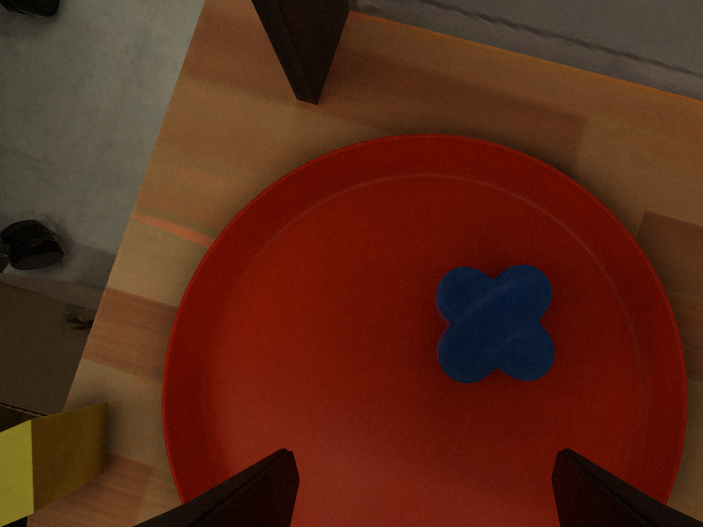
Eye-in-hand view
(1) remaining end effector advance to the blue block seen at [472, 345]?
Solution: 5.0 centimeters.
(2) The spot at [223, 159] within 23 centimeters of the fingers' ends?
Solution: Yes.
(3) How far in the gripper's pointing direction does the spot at [49, 522] lie beyond the fingertips?
Solution: 3.6 centimeters.
(4) need to line the fingers up with the blue block seen at [472, 345], which way, left or right?
Solution: Right.
